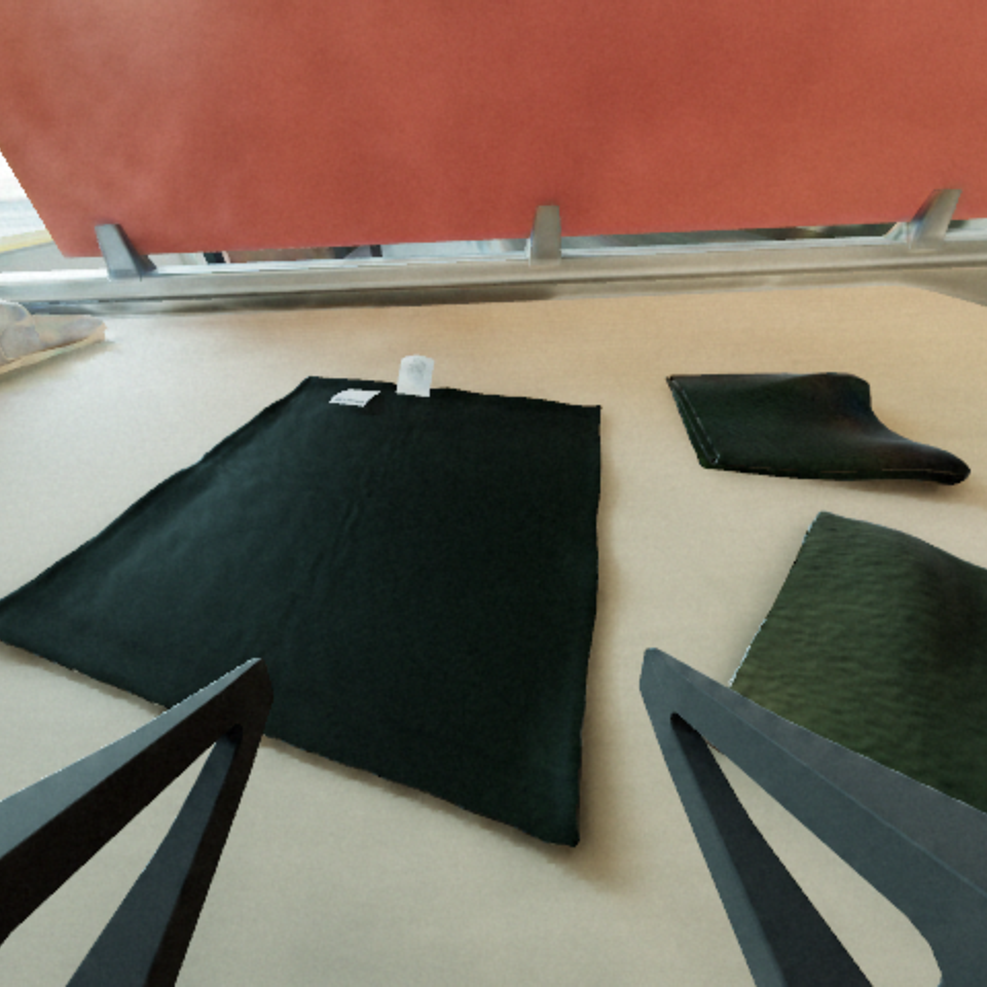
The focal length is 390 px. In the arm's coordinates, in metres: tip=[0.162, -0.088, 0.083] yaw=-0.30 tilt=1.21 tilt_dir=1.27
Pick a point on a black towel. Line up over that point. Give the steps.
Black towel: at (465, 669)
Going straight down, the gripper lands at: (460, 756)
Offset right in the image ≈ 0.003 m
Offset up in the image ≈ 0.034 m
Image right, in the arm's axes = (cos(yaw), sin(yaw)) = (cos(-0.30), sin(-0.30)) = (0.955, -0.296)
Image up, in the arm's axes = (-sin(yaw), cos(yaw)) = (0.296, 0.955)
Move = offset right · image right + offset up · image up = 0.003 · (0.955, -0.296) + 0.034 · (0.296, 0.955) = (0.013, 0.032) m
Goal = tip + move = (0.162, -0.088) + (0.013, 0.032) = (0.175, -0.056) m
Length of the move = √(0.013² + 0.032²) = 0.035 m
Lined up before moving (within 0.02 m)? 0.035 ≥ 0.02, so no
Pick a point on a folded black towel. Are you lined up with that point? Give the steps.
Folded black towel: at (833, 424)
Going straight down, the gripper lands at: (460, 756)
Offset right in the image ≈ 0.302 m
Offset up in the image ≈ 0.215 m
Image right, in the arm's axes = (cos(yaw), sin(yaw)) = (cos(-0.30), sin(-0.30)) = (0.955, -0.296)
Image up, in the arm's axes = (-sin(yaw), cos(yaw)) = (0.296, 0.955)
Move = offset right · image right + offset up · image up = 0.302 · (0.955, -0.296) + 0.215 · (0.296, 0.955) = (0.352, 0.116) m
Goal = tip + move = (0.162, -0.088) + (0.352, 0.116) = (0.514, 0.028) m
Length of the move = √(0.352² + 0.116²) = 0.371 m
Lined up (within 0.02 m)? 0.371 ≥ 0.02, so no
